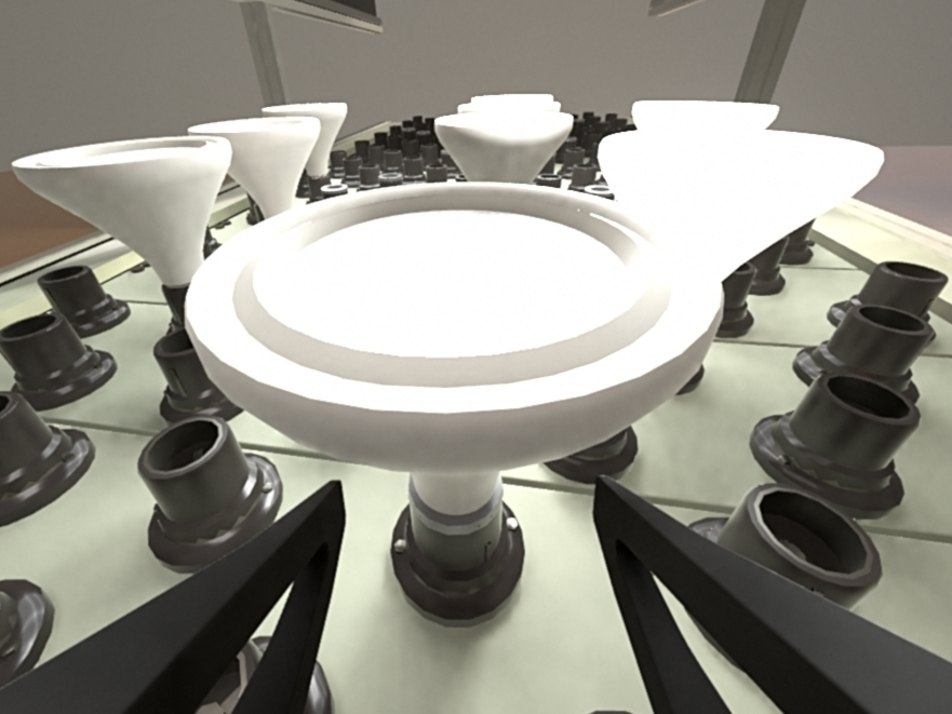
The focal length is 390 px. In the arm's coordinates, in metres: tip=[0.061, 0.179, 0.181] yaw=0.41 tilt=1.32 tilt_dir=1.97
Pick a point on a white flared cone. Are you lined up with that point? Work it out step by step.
White flared cone: pixel (152, 206)
Where the gripper would land, going straight down: (468, 632)
Error right in the image: about -0.189 m
Error up in the image: about 0.179 m
Image right, in the arm's axes = (cos(yaw), sin(yaw)) = (cos(0.41), sin(0.41)) = (0.917, 0.399)
Image up, in the arm's axes = (-sin(yaw), cos(yaw)) = (-0.399, 0.917)
Move = error right * image right + error up * image up = -0.189 * (0.917, 0.399) + 0.179 * (-0.399, 0.917) = (-0.245, 0.089) m
New position = tip + move = (0.061, 0.179) + (-0.245, 0.089) = (-0.184, 0.268) m
Distance to move = sqrt((-0.245)^2 + 0.089^2) = 0.261 m
Lined up (within 0.02 m)? 0.261 >= 0.02, so no
